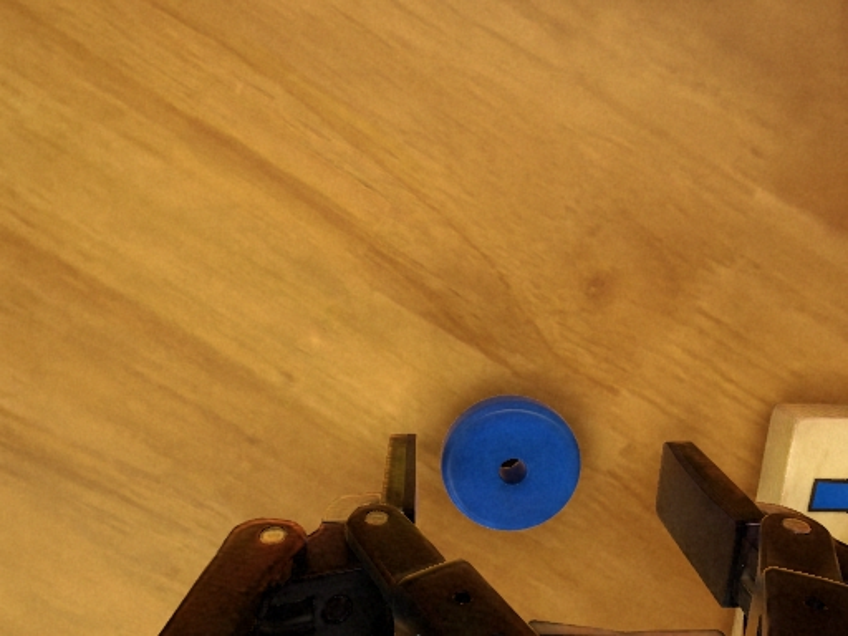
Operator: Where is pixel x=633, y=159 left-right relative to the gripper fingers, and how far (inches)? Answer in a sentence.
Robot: Seen from the wrist camera, pixel x=633, y=159 is offset from the fingertips by 1 in to the right.
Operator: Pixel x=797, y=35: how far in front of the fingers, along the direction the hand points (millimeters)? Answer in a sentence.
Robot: Looking down the gripper's axis, the fingertips are behind pixel x=797, y=35 by 10 mm.
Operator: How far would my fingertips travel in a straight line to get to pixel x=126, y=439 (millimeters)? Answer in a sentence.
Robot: From the fingertips, the distance to pixel x=126, y=439 comes to 113 mm.
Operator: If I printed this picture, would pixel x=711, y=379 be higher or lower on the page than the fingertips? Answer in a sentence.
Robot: Pixel x=711, y=379 is higher in the picture.
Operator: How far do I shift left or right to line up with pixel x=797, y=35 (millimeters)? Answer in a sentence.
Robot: The left-right offset of pixel x=797, y=35 with respect to the end effector is 63 mm to the right.
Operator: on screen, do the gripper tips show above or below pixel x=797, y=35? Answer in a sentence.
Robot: In the shot, the gripper tips are below pixel x=797, y=35.
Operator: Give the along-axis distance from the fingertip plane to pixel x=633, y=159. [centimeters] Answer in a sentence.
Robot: Along the tool axis, pixel x=633, y=159 sits beyond the tool tip by 1 cm.
